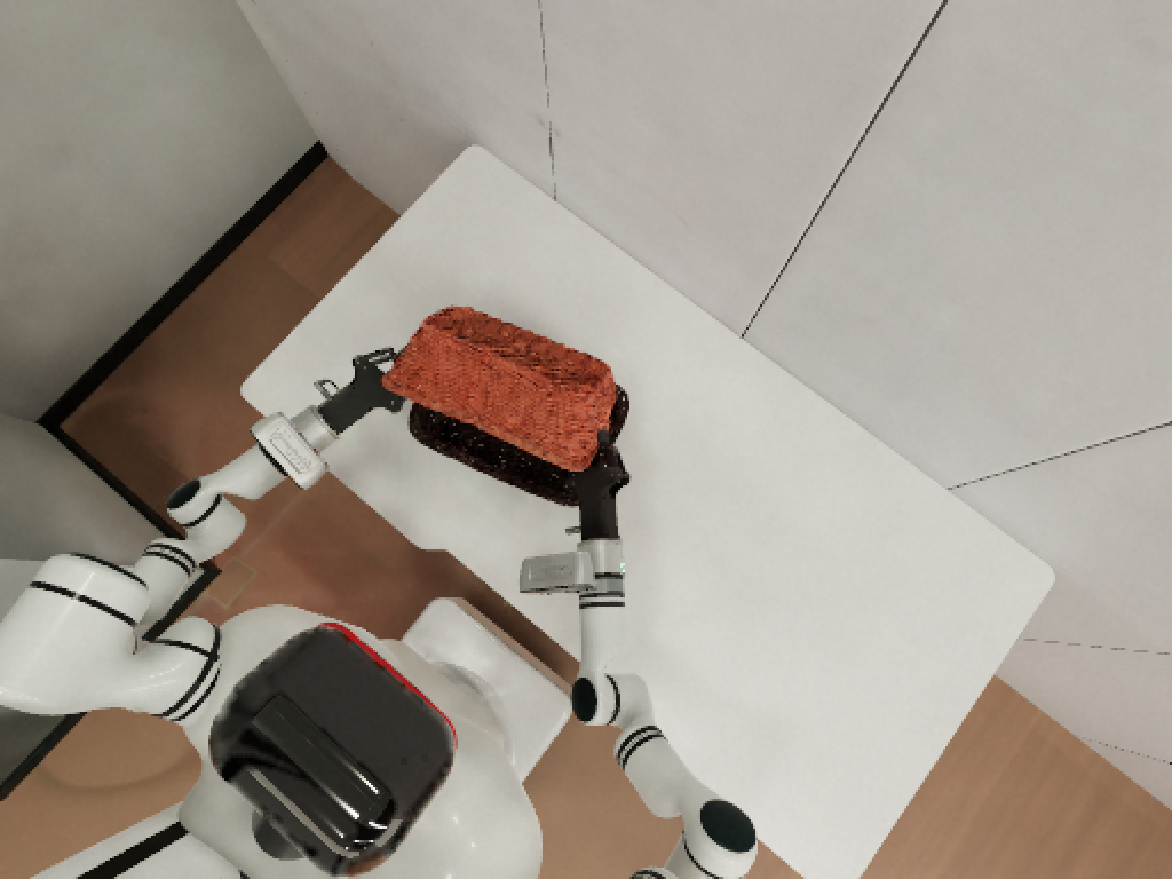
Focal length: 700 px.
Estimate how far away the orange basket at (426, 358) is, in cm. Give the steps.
True size ≈ 29.2 cm
Opposite edges: (410, 337), (608, 425)
Apparent size = √((608 - 410)² + (425 - 337)²) = 217 px
Depth = focal length × true size / apparent size = 700 × 29.2 / 217 = 94.2 cm
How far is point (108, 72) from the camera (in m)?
1.428
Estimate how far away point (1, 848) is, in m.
1.686
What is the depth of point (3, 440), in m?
1.594
